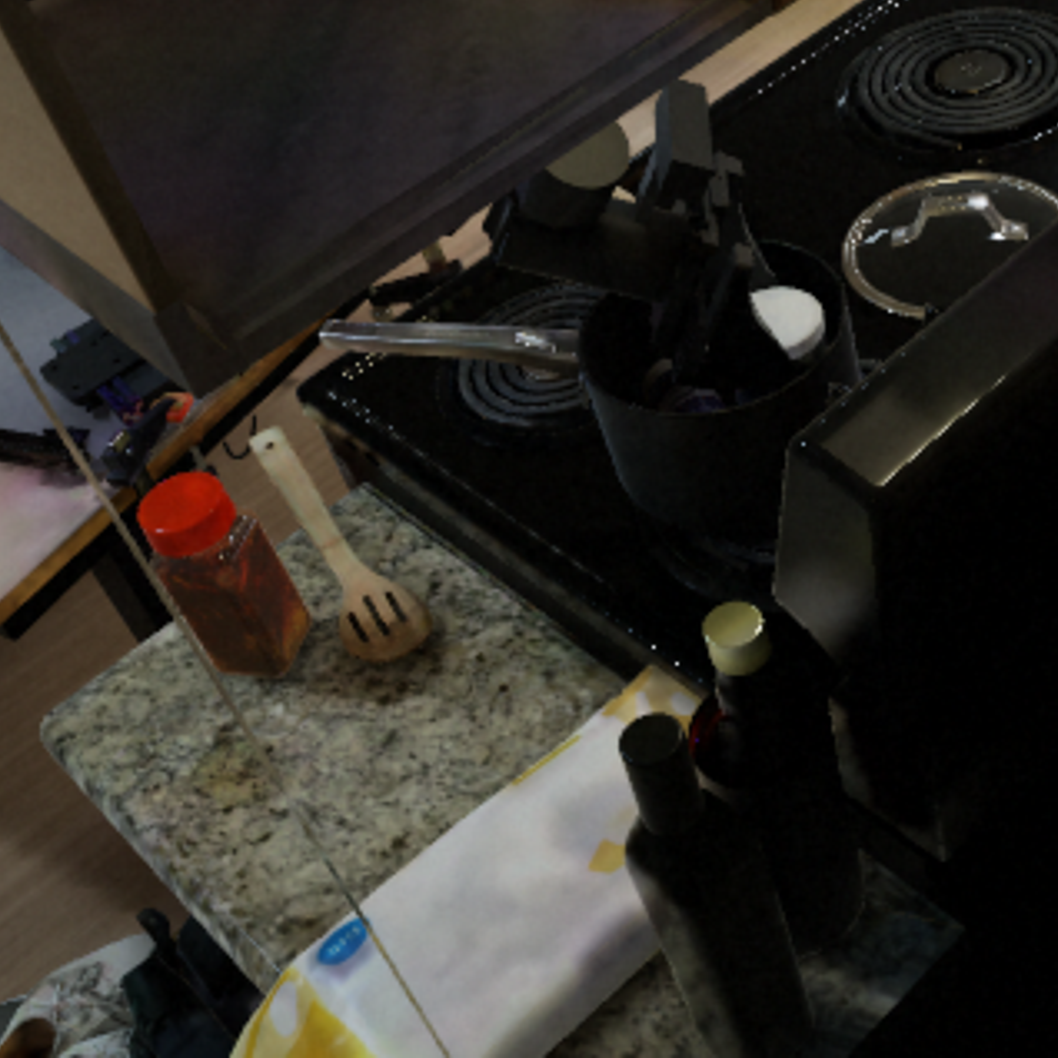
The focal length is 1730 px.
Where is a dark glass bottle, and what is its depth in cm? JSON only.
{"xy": [750, 959], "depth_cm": 85.0}
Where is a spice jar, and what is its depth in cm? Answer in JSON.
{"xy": [244, 633], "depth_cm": 115.1}
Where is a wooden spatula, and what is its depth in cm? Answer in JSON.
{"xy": [307, 517], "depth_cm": 128.6}
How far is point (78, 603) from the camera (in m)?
2.511
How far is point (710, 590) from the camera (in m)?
1.102
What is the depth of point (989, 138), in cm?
147.7
